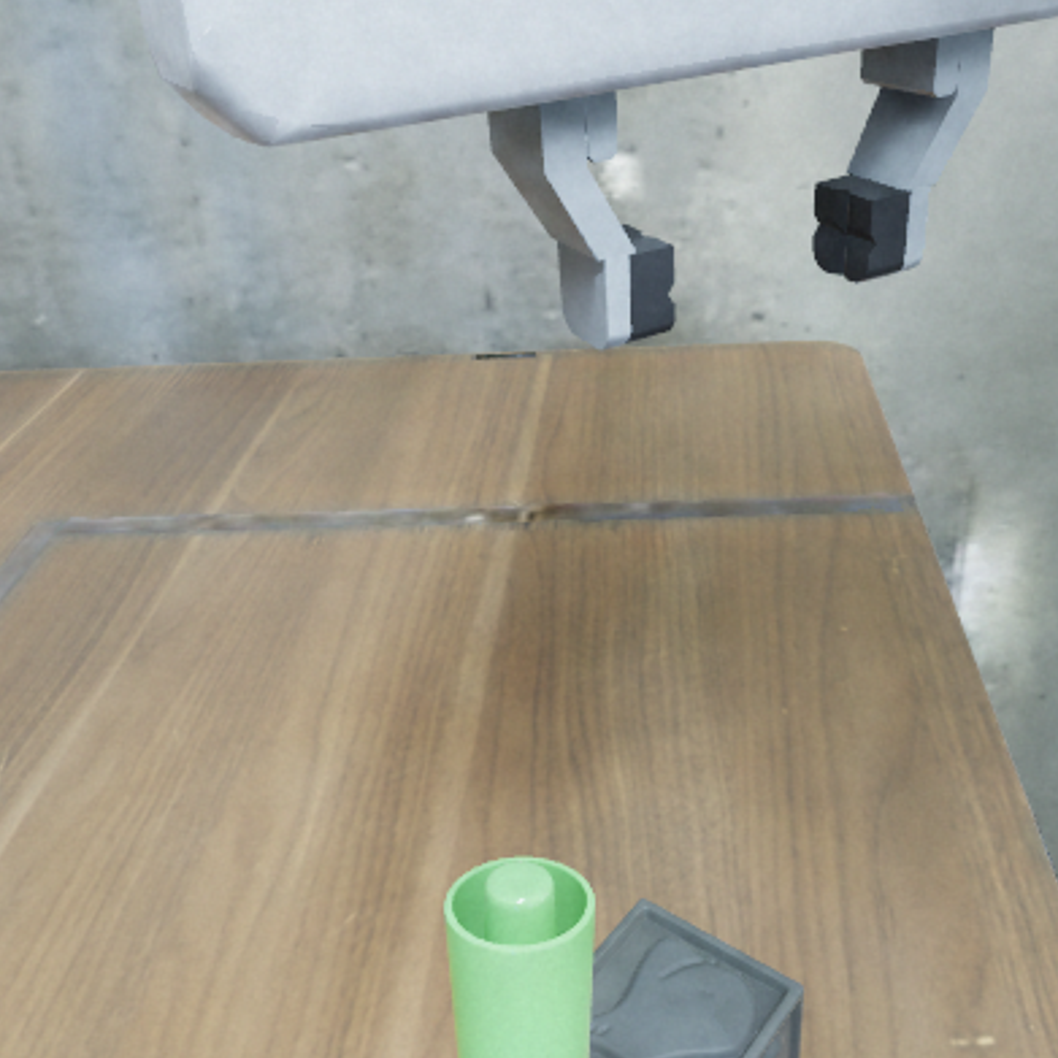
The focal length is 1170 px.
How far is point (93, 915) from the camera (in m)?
0.417
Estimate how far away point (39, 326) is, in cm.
85.3
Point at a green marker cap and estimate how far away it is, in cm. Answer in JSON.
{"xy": [526, 918], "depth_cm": 12.9}
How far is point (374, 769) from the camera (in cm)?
47.3
